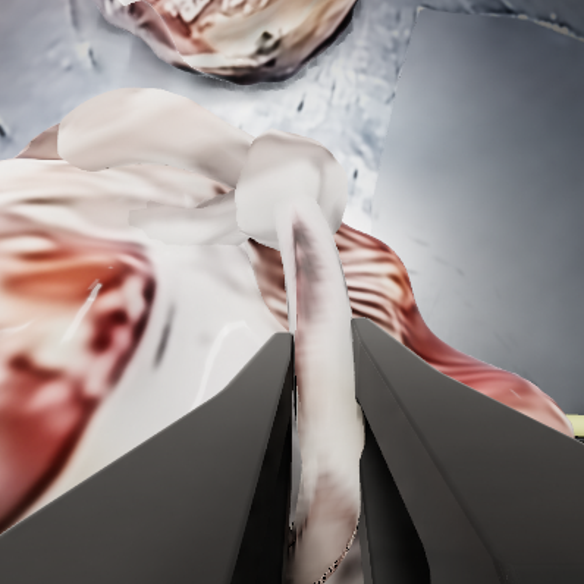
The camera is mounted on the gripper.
How far back from the lens is the spot at x=28, y=184? Report lengths in centimeters. Roughly is fine. Number only.
Answer: 15
How far back from the lens is the spot at x=373, y=367? Report lengths in centimeters. Roughly is fine. Number only.
Answer: 8
How far back from the lens is the spot at x=499, y=380? Report lengths in centimeters. Roughly is fine. Number only.
Answer: 17
How far back from the lens is the spot at x=6, y=62? Report lengths in centimeters. Roughly is fine. Number only.
Answer: 39
How far back from the lens is the spot at x=97, y=333? Report lengths in centimeters. Roughly is fine. Number only.
Answer: 13
How far back from the lens is the spot at x=238, y=207? Report lengths in centimeters. Roughly is fine. Number only.
Answer: 14
In this picture, how far from the camera is the spot at x=141, y=329? Report lengths in centimeters. Roughly is fine. Number only.
Answer: 13
